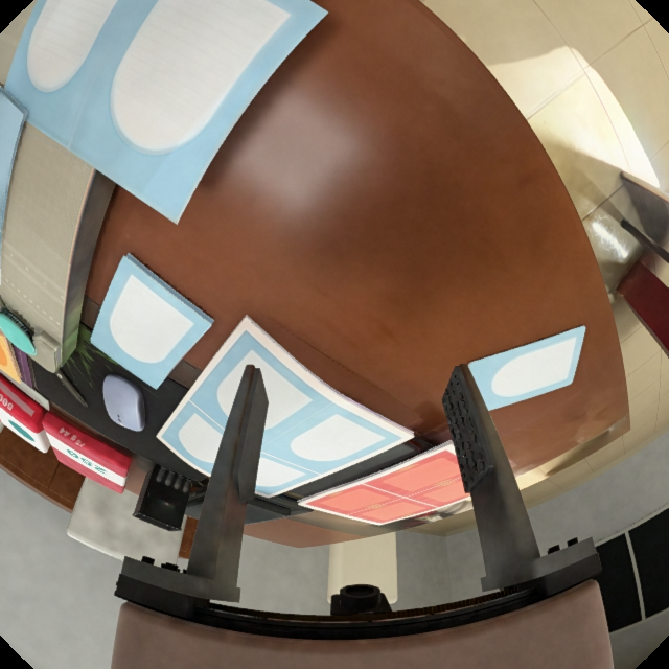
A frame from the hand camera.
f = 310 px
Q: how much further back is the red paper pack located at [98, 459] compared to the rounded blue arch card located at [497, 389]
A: The extra depth of the red paper pack located at [98, 459] over the rounded blue arch card located at [497, 389] is 154mm.
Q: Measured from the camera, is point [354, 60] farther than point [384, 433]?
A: Nope
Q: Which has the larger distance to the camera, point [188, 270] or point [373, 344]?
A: Of point [188, 270] and point [373, 344], the one farther from the camera is point [373, 344].
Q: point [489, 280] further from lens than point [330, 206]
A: Yep
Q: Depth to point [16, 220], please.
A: In this image, the depth of point [16, 220] is roughly 142mm.
